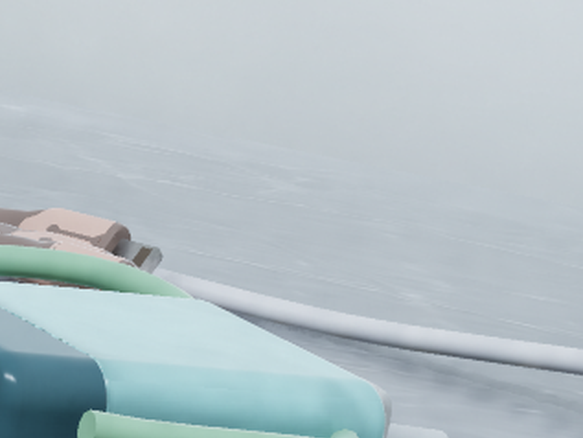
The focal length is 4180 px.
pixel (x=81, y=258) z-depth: 18.9 inches.
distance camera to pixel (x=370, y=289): 25.0 inches.
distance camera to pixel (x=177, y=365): 16.0 inches.
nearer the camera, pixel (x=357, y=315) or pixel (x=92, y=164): Pixel (x=357, y=315).
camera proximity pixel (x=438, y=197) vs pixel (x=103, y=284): Pixel (x=103, y=284).
